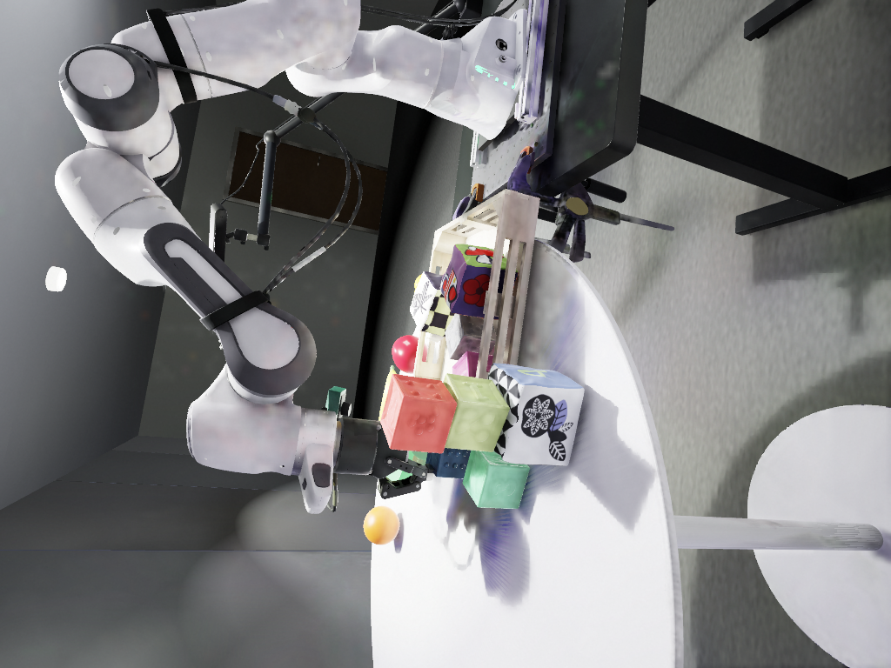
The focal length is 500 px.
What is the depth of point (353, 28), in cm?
74.7
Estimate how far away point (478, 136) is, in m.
1.01
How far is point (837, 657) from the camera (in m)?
1.16
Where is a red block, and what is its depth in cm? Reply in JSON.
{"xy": [426, 419], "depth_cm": 46.0}
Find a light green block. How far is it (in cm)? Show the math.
Position in the image: (485, 412)
Edges: (471, 450), (478, 378)
Span in the image = √((478 − 471)² + (450 − 378)²) = 72 px
Physical span ≈ 7.3 cm
Distance from the camera = focal length × physical span / span in the image = 500 × 7.3 / 72 = 50.7 cm
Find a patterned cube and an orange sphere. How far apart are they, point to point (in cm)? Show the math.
Patterned cube: pixel (541, 395), depth ≈ 47.4 cm
Orange sphere: pixel (378, 525), depth ≈ 95.2 cm
Difference in the image plane ≈ 37.9 cm
Depth difference = 95.2 − 47.4 = 47.8 cm
Straight-line distance = √(difference in the image plane² + depth difference²) = √(37.9² + 47.8²) = 61.0 cm
